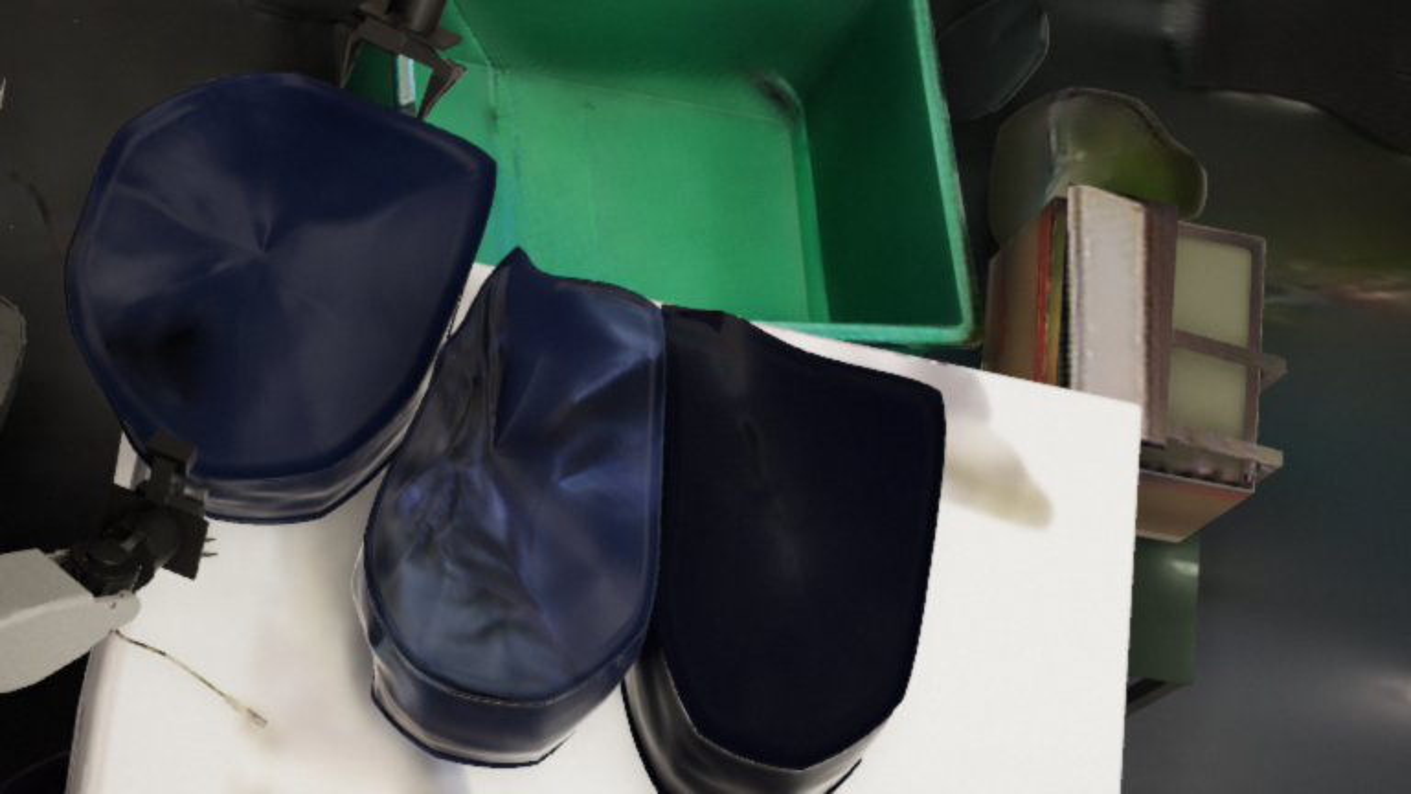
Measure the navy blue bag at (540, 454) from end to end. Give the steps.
Physical span ~ 50.6 cm
Edges: (453, 762), (591, 279)
Span in the image = sqrt((591 - 453)**2 + (762 - 279)**2) = 502 px
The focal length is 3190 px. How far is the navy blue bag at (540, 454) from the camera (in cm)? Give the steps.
Depth = focal length * physical span / span in the image = 3190 * 50.6 / 502 = 321.5 cm
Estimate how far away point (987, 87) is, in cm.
433.4
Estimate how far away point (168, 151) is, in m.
3.23
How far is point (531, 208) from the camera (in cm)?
426.2
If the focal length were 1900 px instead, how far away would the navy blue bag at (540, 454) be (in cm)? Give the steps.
Depth = focal length * physical span / span in the image = 1900 * 50.6 / 502 = 191.5 cm
